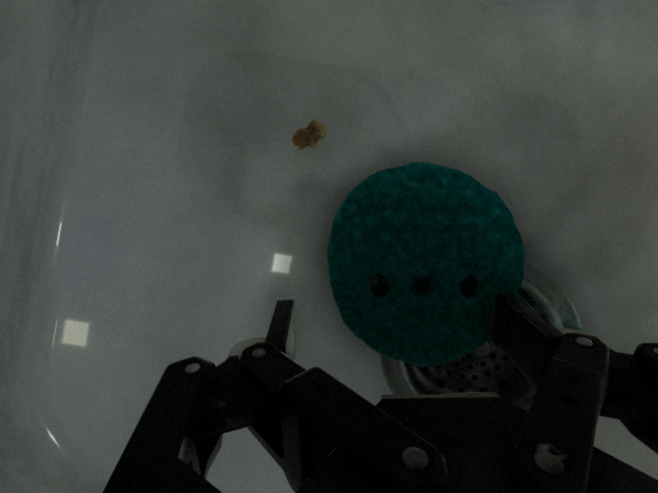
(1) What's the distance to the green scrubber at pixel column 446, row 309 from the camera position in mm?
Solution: 168 mm
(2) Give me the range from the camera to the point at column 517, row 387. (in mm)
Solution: 219 mm
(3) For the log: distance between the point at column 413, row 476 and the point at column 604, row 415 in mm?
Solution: 83 mm
